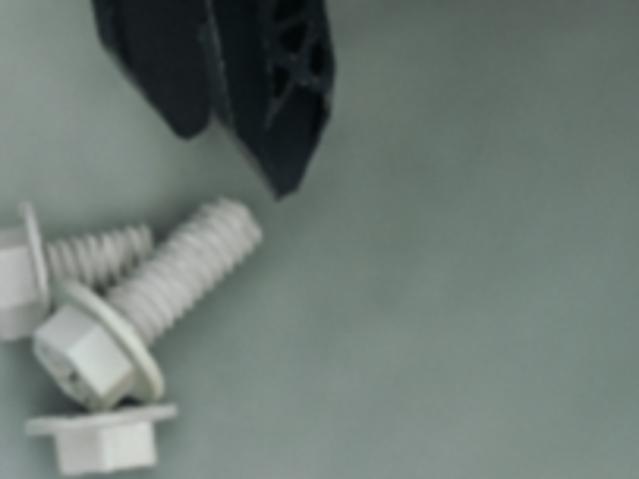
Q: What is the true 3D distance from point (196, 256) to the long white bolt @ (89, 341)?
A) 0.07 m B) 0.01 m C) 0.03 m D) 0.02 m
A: C
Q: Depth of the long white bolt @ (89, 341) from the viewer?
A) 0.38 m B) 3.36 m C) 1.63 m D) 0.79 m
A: C
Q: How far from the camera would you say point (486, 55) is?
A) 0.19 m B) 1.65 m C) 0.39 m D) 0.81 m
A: B
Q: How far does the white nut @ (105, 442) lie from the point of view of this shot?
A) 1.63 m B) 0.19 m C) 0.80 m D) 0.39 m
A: A
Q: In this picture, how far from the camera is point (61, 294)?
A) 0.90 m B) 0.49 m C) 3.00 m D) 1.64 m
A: D
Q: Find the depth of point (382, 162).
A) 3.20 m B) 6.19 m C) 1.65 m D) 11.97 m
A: C
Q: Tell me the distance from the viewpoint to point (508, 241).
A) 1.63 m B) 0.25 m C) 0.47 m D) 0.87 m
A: A
